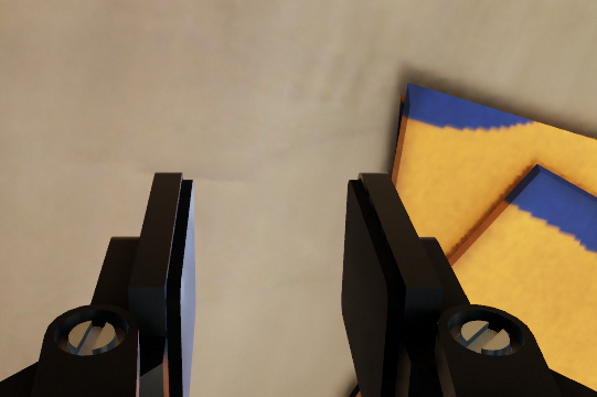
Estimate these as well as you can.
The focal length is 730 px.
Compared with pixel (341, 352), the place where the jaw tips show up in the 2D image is higher.
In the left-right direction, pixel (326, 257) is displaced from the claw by 2.4 centimeters right.
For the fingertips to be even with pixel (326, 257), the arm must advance 8.3 centimeters.
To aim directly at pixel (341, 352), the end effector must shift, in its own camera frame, down.
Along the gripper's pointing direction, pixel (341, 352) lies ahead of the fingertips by 8.3 centimeters.
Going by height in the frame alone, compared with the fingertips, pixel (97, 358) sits lower.
